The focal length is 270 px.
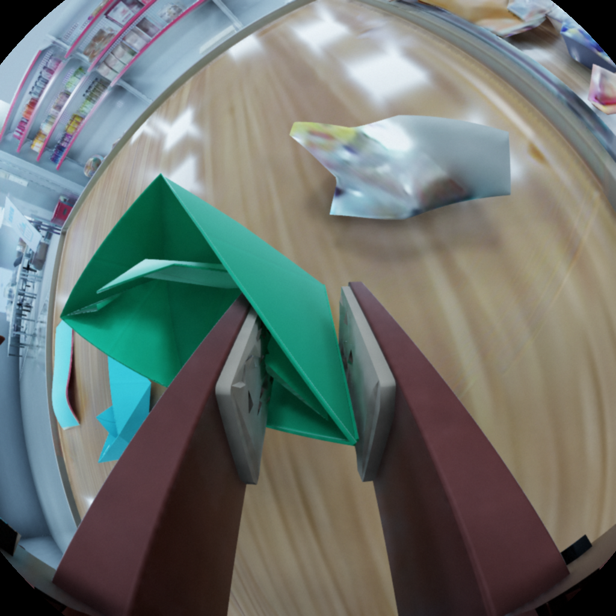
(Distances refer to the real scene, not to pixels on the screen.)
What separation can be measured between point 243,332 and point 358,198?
154 mm

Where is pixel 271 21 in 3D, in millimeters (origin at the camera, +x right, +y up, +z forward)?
(-86, 681, 377)

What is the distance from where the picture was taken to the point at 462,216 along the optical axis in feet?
0.539

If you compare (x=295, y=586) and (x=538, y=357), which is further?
(x=295, y=586)

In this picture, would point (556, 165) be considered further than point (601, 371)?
Yes

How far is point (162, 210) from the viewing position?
10.6 cm

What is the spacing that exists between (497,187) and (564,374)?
12.8cm

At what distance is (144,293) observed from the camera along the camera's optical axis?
0.465 ft

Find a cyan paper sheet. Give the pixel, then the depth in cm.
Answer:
(63, 413), 43.5 cm

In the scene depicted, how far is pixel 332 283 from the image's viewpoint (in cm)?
20.2

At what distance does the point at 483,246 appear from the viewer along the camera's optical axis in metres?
0.155

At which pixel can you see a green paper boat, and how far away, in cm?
(154, 284), 14.6 cm

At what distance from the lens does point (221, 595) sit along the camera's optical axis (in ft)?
0.059

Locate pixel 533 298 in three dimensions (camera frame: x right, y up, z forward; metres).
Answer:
(0.148, 0.006, 0.135)

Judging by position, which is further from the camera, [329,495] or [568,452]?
[329,495]

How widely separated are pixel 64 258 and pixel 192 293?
0.969m

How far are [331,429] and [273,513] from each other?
0.721 ft

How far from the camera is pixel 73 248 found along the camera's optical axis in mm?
612

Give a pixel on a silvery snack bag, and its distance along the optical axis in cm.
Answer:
(385, 166), 15.1 cm

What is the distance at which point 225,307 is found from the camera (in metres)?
0.127
